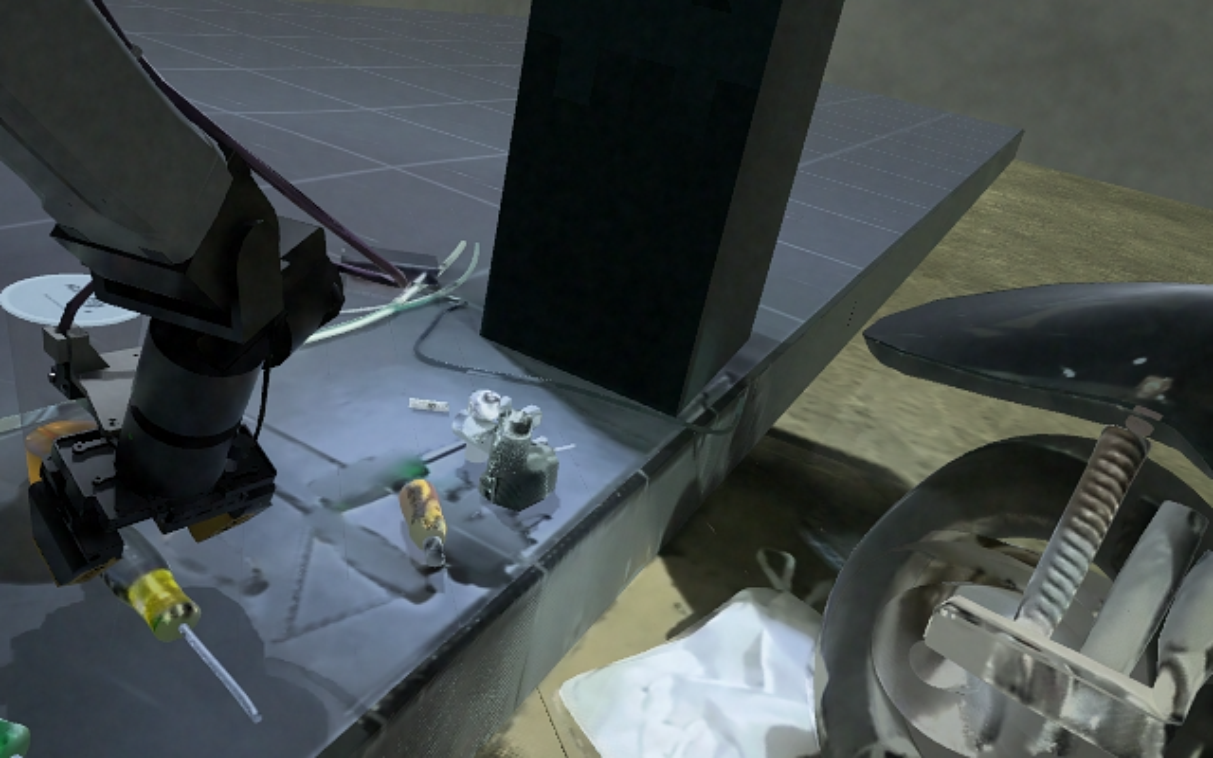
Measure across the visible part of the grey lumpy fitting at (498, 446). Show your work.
True span: about 10.1 cm
Edges: (451, 424), (557, 475)
Span in the image = sqrt((557 - 451)^2 + (475 - 424)^2) = 118 px
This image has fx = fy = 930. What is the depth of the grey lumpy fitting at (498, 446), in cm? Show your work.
Distance = focal length * true span / span in the image = 930 * 10.1 / 118 = 79.6 cm
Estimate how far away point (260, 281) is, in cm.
44.2
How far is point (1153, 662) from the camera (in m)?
0.59
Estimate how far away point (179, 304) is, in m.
0.45
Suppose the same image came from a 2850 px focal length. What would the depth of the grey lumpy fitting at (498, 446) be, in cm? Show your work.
Distance = focal length * true span / span in the image = 2850 * 10.1 / 118 = 243.9 cm
